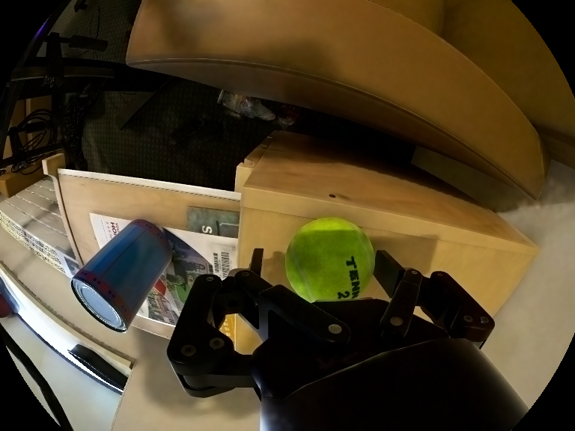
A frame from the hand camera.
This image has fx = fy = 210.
Between the tennis ball at pixel (316, 261) and the grey-green document at pixel (227, 224), the nearer to the camera turns out to be the tennis ball.
In the depth comparison of pixel (445, 266) and the blue tin at pixel (132, 250), the closer one is the blue tin at pixel (132, 250).
In camera coordinates, pixel (185, 187) has a depth of 8.0in.
The distance from the camera to pixel (73, 174) is 7.4in.
